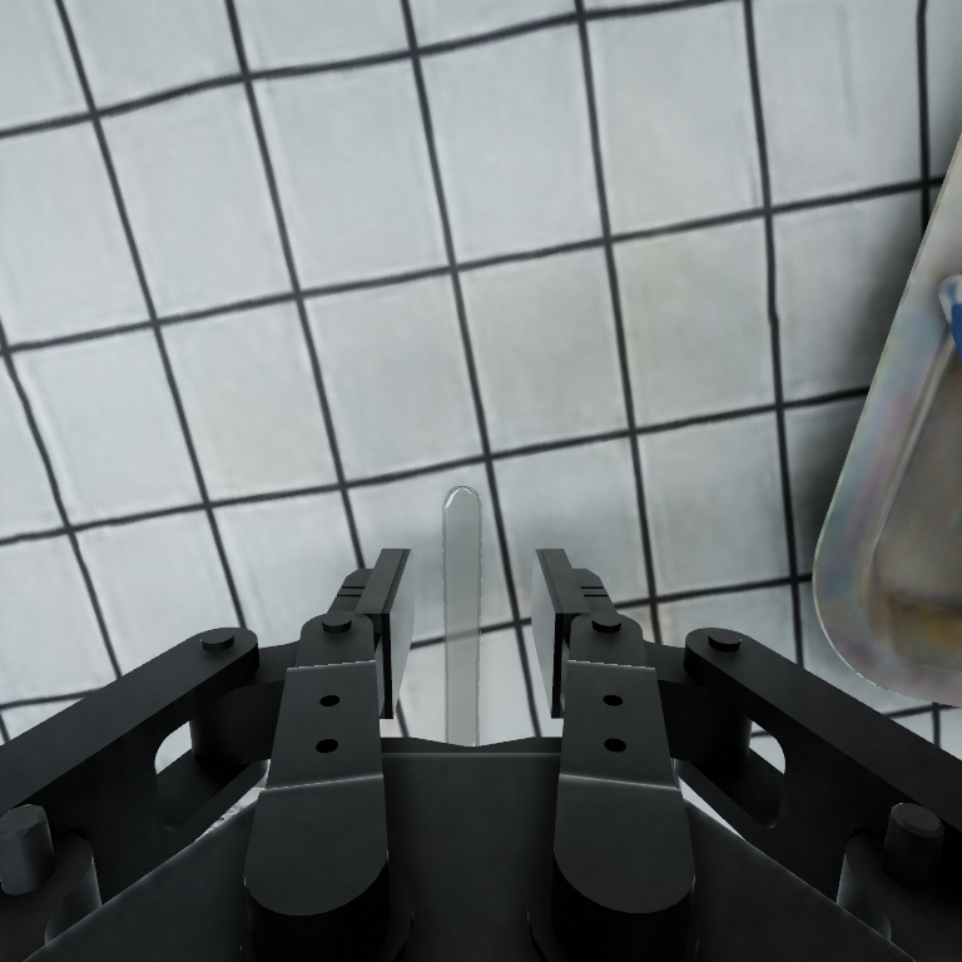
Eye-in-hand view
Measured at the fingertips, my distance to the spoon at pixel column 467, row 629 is 2.7 cm.
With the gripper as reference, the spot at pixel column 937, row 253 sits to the right.
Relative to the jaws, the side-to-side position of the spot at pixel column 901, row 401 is 9.9 cm to the right.
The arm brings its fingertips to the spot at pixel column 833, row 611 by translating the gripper 8.9 cm to the right, 0.8 cm down and 0.8 cm forward.
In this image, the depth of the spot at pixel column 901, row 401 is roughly 15.3 cm.
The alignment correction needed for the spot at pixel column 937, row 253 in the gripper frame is 10.2 cm to the right and 7.6 cm up.
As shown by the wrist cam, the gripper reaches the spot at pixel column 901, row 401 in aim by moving up.
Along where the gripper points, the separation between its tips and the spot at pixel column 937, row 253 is 1.1 cm.
